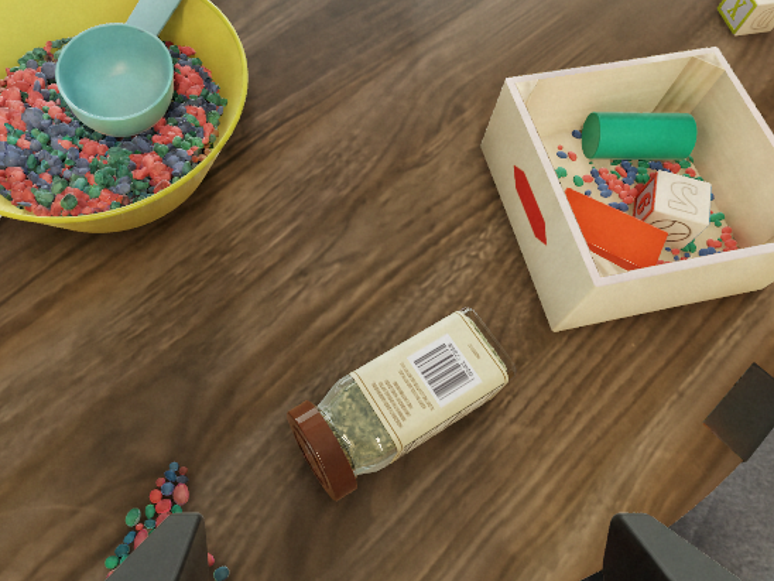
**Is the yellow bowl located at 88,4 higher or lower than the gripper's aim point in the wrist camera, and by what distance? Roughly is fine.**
Up 7 centimeters.

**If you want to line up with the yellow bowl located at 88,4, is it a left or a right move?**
Left.

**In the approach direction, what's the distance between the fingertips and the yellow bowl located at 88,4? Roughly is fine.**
36 centimeters.

